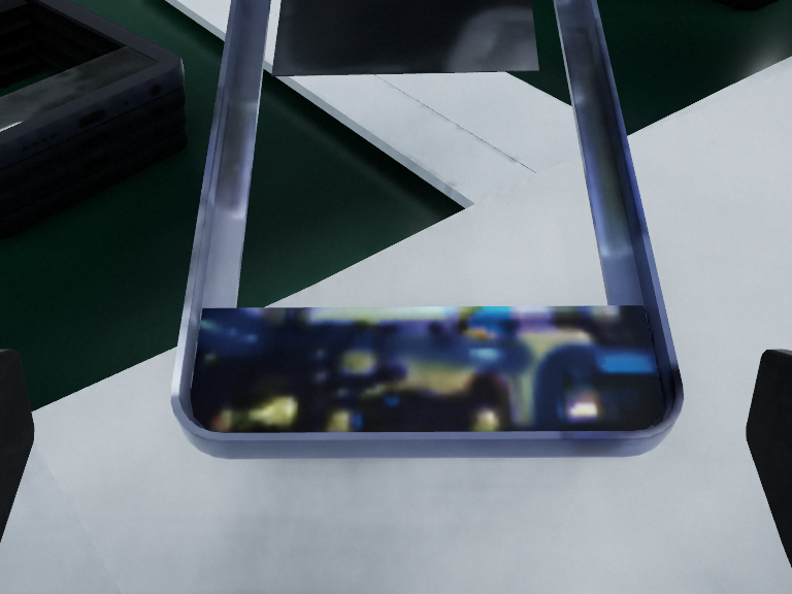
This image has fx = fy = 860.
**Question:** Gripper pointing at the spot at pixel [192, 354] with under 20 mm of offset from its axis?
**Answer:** no

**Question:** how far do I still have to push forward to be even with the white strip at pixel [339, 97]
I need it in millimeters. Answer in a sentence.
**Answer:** That'd be 196 mm.

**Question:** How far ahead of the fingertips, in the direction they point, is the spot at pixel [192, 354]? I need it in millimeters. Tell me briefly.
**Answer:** 18 mm ahead.

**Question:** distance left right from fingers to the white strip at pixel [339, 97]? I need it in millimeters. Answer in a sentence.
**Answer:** It's 16 mm left.

